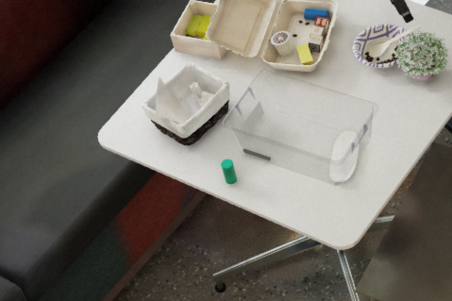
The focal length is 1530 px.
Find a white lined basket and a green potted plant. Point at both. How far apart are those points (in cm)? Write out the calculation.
White lined basket: at (204, 80), depth ≈ 378.9 cm
Green potted plant: at (411, 51), depth ≈ 368.8 cm
Gap in the image plane ≈ 51.2 cm
Depth gap = 378.9 − 368.8 = 10.1 cm
Distance = √(gap in the image plane² + depth gap²) = √(51.2² + 10.1²) = 52.2 cm
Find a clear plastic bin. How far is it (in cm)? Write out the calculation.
Location: (260, 120)
Edge pixels: (234, 106), (365, 147)
Size in pixels = √((365 − 234)² + (147 − 106)²) = 137 px
Actual size ≈ 33.0 cm
Depth = focal length × actual size ÷ size in pixels = 1530 × 33.0 ÷ 137 = 368.5 cm
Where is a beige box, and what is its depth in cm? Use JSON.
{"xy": [177, 37], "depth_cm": 389.8}
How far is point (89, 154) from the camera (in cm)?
411.2
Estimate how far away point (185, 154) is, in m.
3.722
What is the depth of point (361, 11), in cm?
394.5
